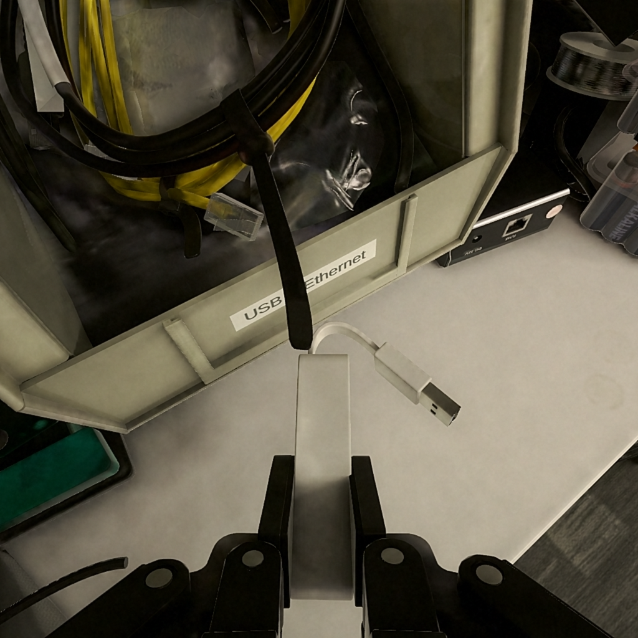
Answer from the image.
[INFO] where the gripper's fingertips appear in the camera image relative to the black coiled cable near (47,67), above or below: Below.
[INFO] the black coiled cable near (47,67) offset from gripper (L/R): Left 0.11 metres.
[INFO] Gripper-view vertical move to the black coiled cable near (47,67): Up.
